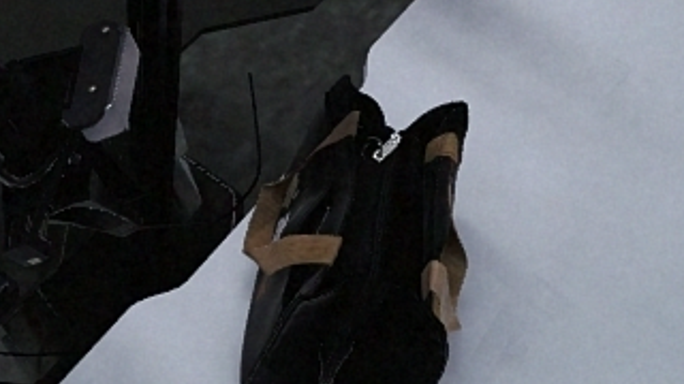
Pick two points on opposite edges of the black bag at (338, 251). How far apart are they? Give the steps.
Real span ≈ 20.6 cm
Edge pixels: (244, 242), (467, 265)
Span in pixels = √((467 − 244)² + (265 − 242)²) = 224 px
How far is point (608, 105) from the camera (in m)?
1.044
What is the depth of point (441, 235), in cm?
84.5
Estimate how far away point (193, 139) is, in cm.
184.8
